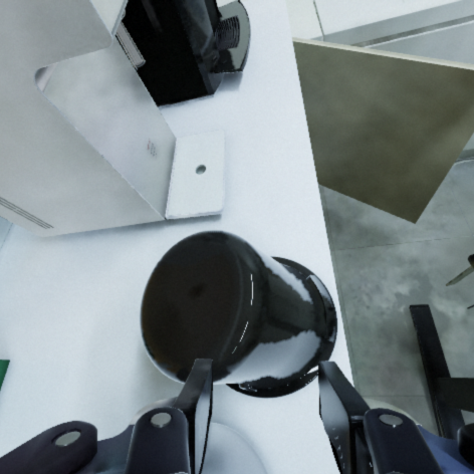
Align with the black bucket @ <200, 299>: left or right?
left
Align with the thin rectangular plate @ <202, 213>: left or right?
left
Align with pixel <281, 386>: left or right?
right
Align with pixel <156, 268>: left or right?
left
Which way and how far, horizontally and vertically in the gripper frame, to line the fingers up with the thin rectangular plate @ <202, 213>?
left: 80 mm / up: 108 mm
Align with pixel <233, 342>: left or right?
left
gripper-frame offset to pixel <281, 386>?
right: 28 mm / down: 99 mm / forward: 191 mm
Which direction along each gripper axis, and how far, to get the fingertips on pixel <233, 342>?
left: 18 mm / down: 12 mm / forward: 79 mm
